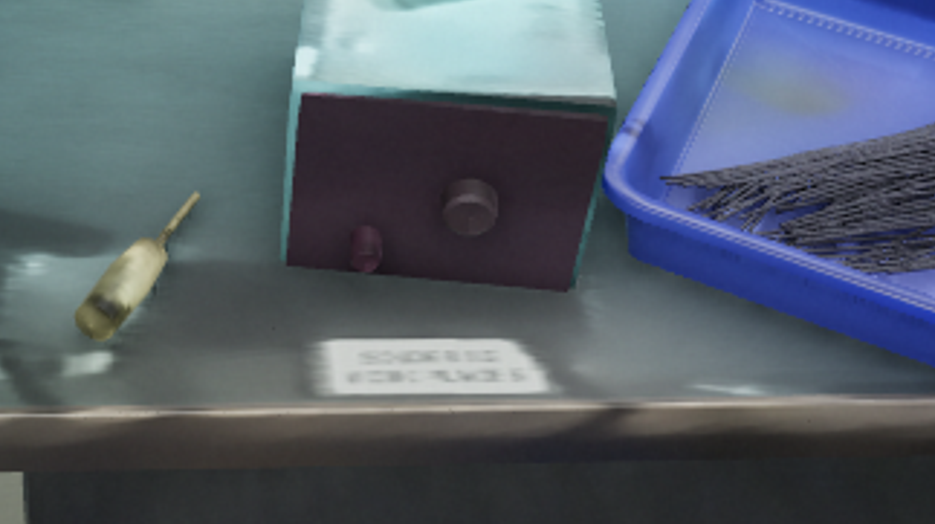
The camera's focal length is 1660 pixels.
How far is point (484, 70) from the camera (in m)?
0.66
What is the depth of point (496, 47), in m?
0.68
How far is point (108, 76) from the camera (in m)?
0.82
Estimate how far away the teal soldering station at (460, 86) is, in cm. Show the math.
Actual span ≈ 12.6 cm
Edge pixels: (295, 72), (616, 101)
Span in the image = √((616 - 295)² + (101 - 72)²) = 322 px
Distance from the camera = focal length · actual span / span in the image = 1660 · 12.6 / 322 = 65.0 cm
